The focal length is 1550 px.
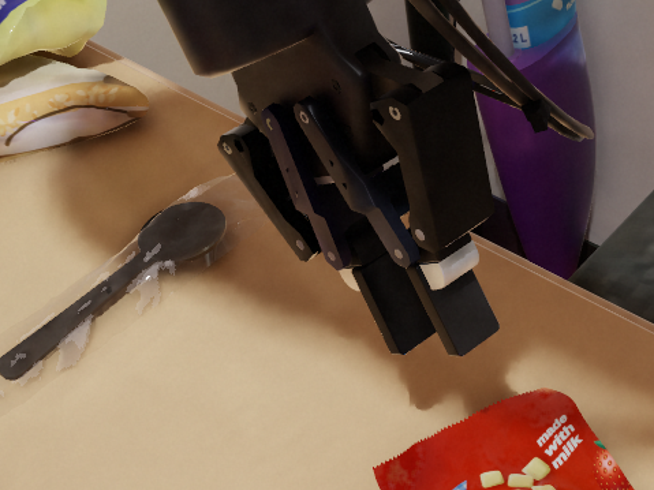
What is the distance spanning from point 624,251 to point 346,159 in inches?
26.13

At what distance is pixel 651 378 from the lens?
65.3 cm

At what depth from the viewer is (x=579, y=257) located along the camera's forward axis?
67.93 inches

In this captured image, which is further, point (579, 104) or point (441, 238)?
point (579, 104)

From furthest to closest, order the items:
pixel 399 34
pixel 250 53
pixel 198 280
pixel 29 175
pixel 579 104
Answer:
pixel 399 34 > pixel 579 104 > pixel 29 175 > pixel 198 280 > pixel 250 53

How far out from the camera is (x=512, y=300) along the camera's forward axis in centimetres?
69.5

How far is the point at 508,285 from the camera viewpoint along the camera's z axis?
0.703 metres

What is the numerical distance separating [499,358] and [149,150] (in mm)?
233

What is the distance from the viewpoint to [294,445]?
0.643 m

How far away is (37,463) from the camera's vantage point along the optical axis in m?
0.649

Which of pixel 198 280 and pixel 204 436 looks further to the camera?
pixel 198 280

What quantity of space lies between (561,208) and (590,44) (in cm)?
16.8

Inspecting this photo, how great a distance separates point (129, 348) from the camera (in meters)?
0.694

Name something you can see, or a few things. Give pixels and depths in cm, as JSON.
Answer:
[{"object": "black plastic spoon", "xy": [179, 253], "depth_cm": 72.3}]

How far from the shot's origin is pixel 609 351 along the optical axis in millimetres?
667

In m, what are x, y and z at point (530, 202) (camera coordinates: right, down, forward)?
(0.205, -0.043, 1.561)

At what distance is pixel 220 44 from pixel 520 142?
3.354 ft

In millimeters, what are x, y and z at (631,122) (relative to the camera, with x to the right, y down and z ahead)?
(308, -124, 1569)
